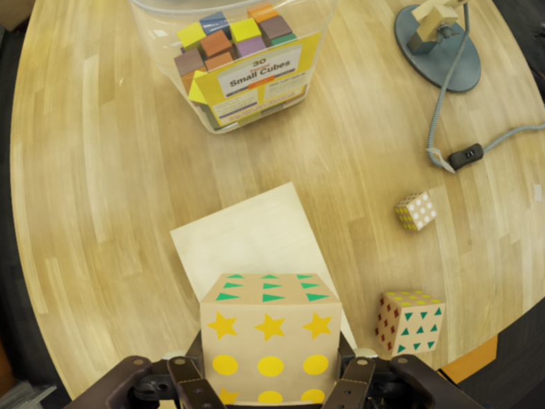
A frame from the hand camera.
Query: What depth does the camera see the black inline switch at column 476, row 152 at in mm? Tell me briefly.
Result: 251 millimeters from the camera.
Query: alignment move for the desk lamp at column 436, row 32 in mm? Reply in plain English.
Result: Needs 190 millimeters right and 278 millimeters up to point at the desk lamp at column 436, row 32.
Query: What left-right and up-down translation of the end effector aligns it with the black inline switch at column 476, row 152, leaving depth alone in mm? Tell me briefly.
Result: Shift it 251 millimeters right and 150 millimeters up.
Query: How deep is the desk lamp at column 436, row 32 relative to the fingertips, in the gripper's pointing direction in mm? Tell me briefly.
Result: About 48 millimeters along the axis.
